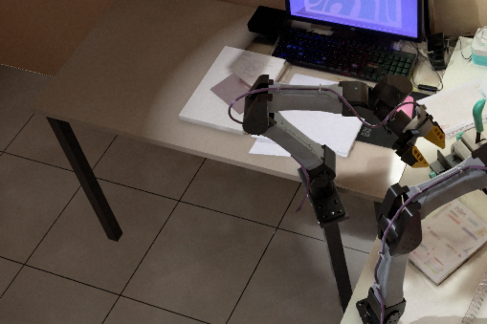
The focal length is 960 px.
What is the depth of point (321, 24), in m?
2.962
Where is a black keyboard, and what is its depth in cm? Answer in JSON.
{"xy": [321, 55], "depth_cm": 295.2}
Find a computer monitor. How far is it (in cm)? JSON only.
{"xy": [359, 4], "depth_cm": 286.7}
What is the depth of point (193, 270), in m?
3.367
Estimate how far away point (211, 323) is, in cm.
321.1
